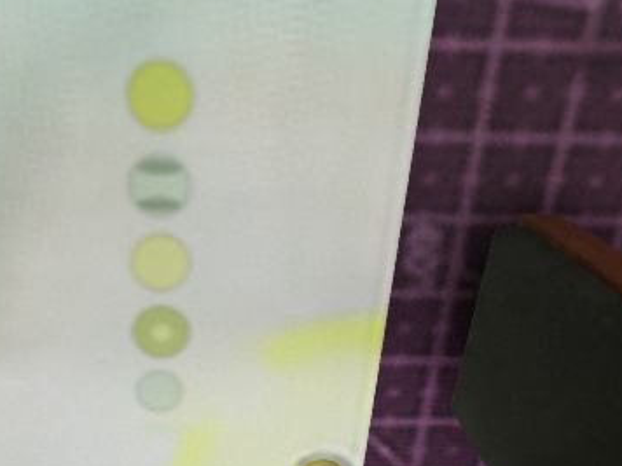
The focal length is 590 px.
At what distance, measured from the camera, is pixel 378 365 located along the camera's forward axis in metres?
0.081

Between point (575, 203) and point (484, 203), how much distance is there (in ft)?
0.036

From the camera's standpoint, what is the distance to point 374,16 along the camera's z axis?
0.214 ft

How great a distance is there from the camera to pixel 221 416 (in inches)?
3.12

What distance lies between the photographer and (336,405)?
82mm

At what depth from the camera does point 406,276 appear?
0.078 metres

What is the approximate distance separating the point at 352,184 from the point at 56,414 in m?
0.049

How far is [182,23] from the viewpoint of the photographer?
6.1 cm

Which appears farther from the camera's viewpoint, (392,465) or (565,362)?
(392,465)

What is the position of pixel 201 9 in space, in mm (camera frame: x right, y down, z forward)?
(-12, -23, 61)

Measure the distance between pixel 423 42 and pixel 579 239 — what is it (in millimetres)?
26

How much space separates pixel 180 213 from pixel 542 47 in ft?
0.144

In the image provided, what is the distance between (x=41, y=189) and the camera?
0.064 meters

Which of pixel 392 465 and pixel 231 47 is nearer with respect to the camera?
pixel 231 47

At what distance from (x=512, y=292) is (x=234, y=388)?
36 millimetres

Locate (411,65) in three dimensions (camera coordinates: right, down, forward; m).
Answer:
(0.010, -0.018, 0.068)

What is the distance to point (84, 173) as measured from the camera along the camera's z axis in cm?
6.4

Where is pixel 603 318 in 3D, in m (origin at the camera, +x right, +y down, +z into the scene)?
(0.023, 0.007, 0.052)

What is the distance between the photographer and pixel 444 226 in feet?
0.251

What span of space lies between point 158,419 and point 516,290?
1.86 inches
